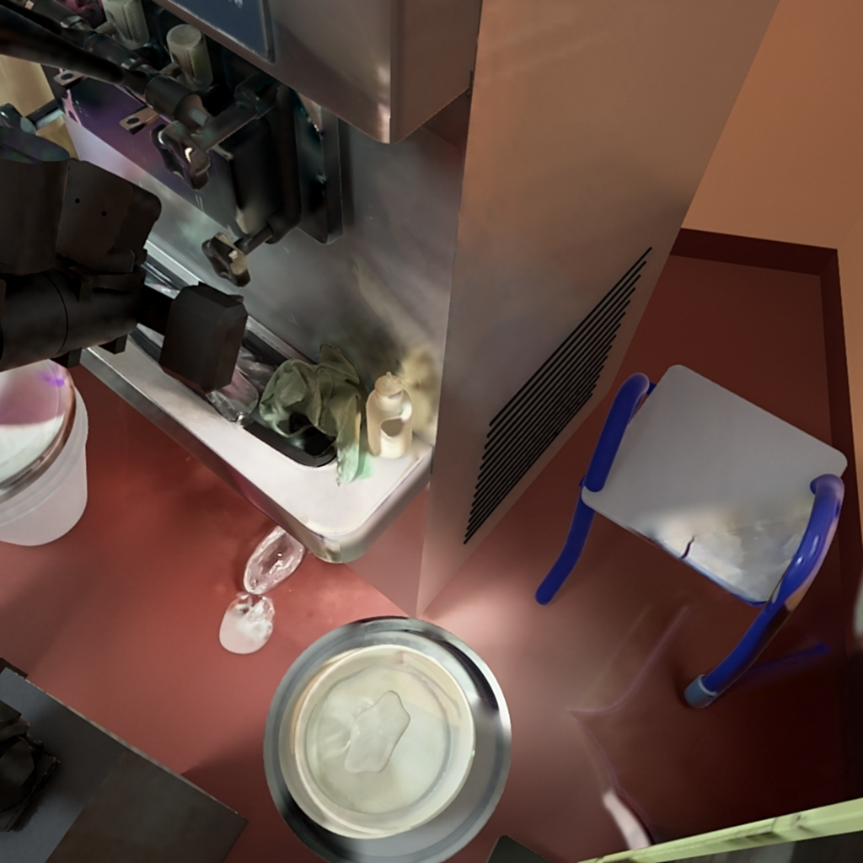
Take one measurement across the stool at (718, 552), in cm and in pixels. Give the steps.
Real span: about 35.2 cm
Endpoints: (582, 478), (801, 598)
Span in the image = sqrt((801 - 582)^2 + (598 - 478)^2) = 250 px
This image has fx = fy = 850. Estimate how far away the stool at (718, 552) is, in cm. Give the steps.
Depth = focal length * real span / span in the image = 850 * 35.2 / 250 = 119.7 cm
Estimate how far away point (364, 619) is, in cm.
114.1
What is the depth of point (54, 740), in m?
0.744
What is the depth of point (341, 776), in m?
0.921
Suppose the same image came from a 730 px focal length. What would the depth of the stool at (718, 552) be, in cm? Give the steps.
Depth = focal length * real span / span in the image = 730 * 35.2 / 250 = 102.8 cm
